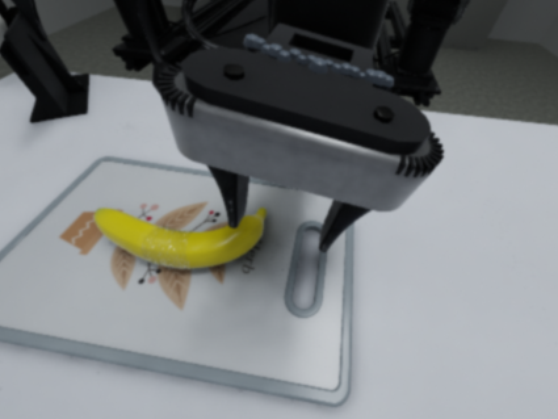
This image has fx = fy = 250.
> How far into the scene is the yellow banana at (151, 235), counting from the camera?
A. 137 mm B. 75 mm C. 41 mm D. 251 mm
D. 251 mm
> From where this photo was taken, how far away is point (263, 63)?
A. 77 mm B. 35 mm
A. 77 mm
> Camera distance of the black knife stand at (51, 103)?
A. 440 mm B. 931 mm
A. 440 mm
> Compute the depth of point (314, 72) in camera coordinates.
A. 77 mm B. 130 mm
A. 77 mm
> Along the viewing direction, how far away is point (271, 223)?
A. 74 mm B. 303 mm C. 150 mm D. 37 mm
B. 303 mm
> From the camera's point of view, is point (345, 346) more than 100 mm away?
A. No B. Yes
B. Yes
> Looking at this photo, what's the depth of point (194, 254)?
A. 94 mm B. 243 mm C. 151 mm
B. 243 mm
